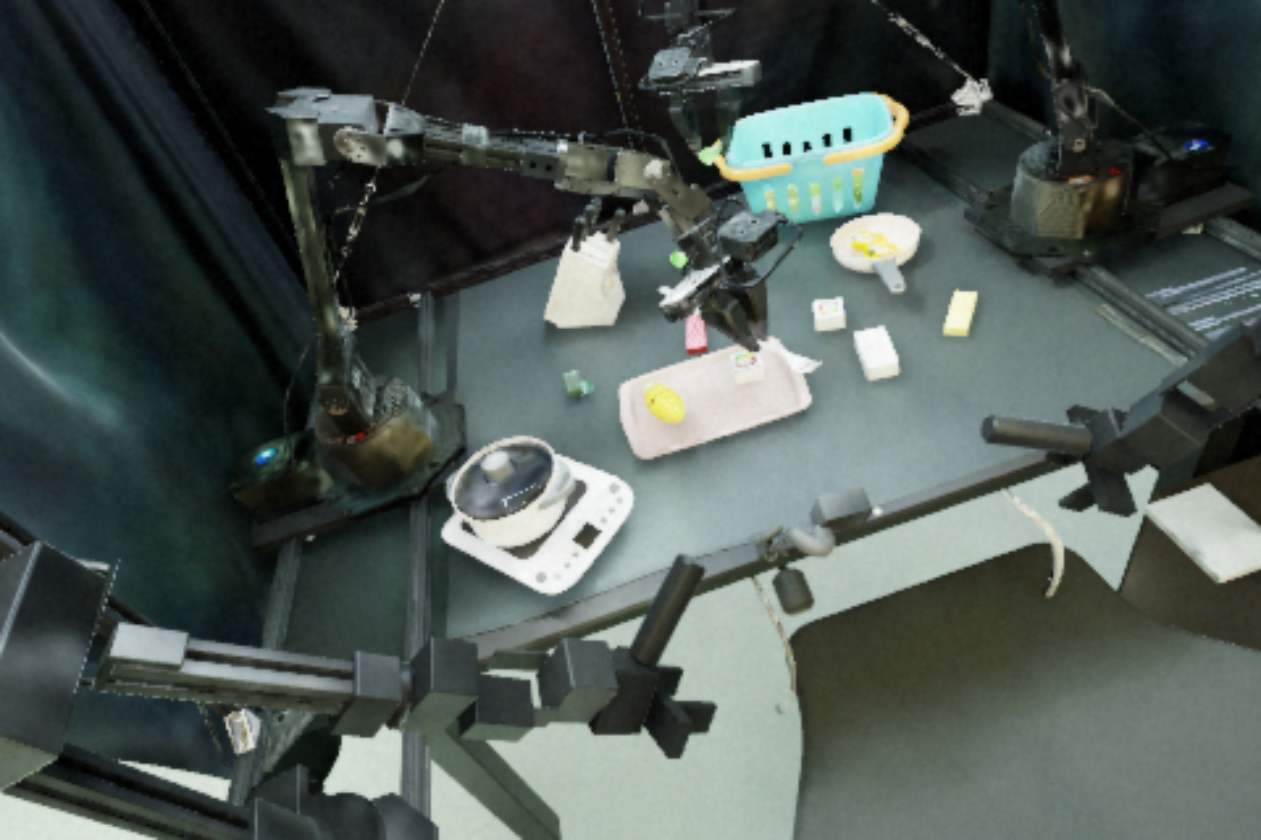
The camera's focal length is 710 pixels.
The span of the pot lid at <503, 479> from edge to edge is 107 millimeters.
Along the camera's viewing axis, the pot lid at <503, 479> is 740 millimeters out.
